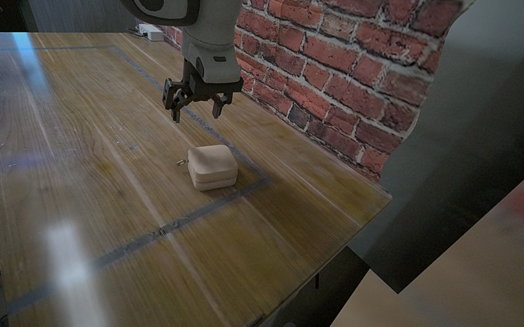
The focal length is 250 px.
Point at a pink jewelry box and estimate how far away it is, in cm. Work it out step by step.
Pixel: (208, 167)
Edge pixels: (189, 170), (236, 162)
Apparent span = sqrt((236 - 189)**2 + (170 - 162)**2) = 48 px
Physical span ~ 11.0 cm
Distance from the camera = focal length * physical span / apparent span = 250 * 11.0 / 48 = 57.3 cm
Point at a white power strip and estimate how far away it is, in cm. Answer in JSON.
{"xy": [154, 35], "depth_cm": 129.2}
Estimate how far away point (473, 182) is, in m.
1.01
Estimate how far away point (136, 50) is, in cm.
115.8
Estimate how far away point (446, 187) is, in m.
1.09
